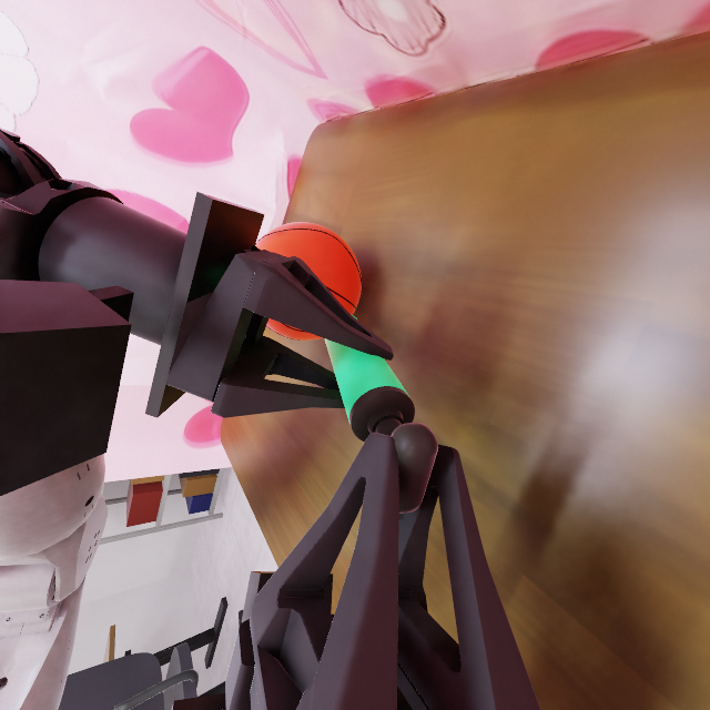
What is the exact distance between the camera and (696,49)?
0.524 feet

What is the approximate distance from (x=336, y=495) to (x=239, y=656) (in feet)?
0.176

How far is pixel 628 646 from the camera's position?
0.494ft

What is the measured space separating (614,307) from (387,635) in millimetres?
203

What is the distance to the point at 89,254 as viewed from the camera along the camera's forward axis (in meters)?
0.117

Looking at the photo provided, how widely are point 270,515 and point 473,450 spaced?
1.207 feet

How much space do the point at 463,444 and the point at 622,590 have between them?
11.0 centimetres

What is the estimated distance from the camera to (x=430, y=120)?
30.3 centimetres

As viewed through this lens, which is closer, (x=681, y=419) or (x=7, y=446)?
(x=7, y=446)

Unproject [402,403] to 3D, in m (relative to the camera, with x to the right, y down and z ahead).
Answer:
(0.020, 0.020, 0.123)

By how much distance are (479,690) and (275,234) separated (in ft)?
1.013

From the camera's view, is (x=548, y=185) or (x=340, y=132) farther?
(x=340, y=132)

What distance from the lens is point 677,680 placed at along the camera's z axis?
13.7 cm

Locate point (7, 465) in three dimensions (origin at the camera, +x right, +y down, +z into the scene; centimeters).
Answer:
(-7.5, 2.4, 6.2)

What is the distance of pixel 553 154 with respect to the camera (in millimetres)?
209

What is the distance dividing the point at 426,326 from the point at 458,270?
5.7 centimetres

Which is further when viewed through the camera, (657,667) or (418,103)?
(418,103)

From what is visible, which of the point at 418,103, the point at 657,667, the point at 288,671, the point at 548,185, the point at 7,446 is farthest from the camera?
the point at 418,103

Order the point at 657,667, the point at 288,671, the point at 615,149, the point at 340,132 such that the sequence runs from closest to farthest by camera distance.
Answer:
the point at 288,671, the point at 657,667, the point at 615,149, the point at 340,132

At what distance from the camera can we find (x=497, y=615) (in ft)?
0.264

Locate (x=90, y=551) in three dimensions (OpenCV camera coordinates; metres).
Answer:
(-0.340, 0.253, 0.372)

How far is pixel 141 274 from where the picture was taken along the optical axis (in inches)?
4.71

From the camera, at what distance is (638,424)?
15.8 cm
